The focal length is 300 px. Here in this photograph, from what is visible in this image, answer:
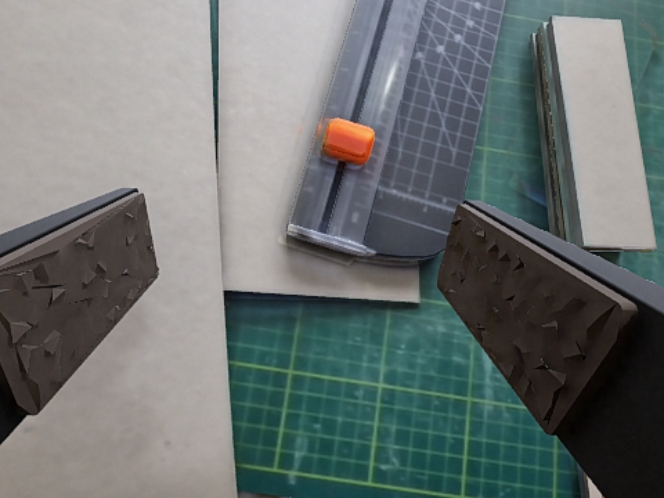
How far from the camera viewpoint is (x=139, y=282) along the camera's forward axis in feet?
0.233

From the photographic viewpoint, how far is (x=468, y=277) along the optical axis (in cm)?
7.5

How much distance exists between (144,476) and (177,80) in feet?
0.635

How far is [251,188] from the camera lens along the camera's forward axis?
0.170m

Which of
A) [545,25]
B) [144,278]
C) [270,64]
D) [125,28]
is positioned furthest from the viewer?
[545,25]

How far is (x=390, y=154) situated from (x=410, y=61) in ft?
0.189

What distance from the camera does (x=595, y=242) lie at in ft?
0.584

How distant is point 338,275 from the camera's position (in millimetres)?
173

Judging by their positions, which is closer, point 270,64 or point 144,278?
point 144,278

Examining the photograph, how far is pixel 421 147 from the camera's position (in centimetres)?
18.2

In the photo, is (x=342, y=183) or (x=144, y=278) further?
(x=342, y=183)

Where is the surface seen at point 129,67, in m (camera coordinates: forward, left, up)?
(0.138, 0.100, 0.089)

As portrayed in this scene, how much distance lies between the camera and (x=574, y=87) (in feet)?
0.634

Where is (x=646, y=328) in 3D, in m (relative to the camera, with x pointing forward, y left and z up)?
(0.041, -0.037, -0.010)

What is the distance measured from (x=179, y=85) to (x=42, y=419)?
167 millimetres

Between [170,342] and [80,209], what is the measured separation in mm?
105

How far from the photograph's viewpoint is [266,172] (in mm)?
173
